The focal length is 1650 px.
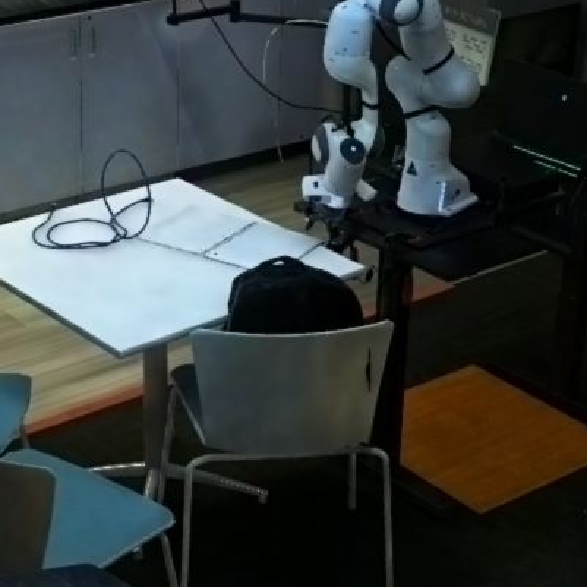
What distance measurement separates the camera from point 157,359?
13.927 feet

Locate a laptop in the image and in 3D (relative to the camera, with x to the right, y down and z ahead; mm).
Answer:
(583, 120), at (767, -457, 4376)

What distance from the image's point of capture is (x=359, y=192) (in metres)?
4.15

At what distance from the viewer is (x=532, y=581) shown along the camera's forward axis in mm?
4167

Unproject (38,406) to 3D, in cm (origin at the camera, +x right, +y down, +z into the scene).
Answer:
(-75.1, 33.2, 487.7)

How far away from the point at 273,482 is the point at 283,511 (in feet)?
0.49

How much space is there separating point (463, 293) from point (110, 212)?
1.76 m

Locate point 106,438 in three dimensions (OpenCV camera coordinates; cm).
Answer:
(-53.5, 41.4, 472.4)

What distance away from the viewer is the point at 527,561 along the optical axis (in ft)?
13.94

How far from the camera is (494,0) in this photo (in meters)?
5.76

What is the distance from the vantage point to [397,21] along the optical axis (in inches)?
152.06

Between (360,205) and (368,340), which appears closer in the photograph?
(368,340)

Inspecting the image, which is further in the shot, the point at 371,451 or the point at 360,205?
the point at 360,205

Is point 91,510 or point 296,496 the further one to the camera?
point 296,496

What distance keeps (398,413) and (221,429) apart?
0.83 metres

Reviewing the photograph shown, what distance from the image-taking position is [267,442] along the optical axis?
12.432 feet

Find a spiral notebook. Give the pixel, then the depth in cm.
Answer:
(182, 230), 427.8 cm

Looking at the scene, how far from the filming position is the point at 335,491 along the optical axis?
4518 mm

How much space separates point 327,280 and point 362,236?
1.972 ft
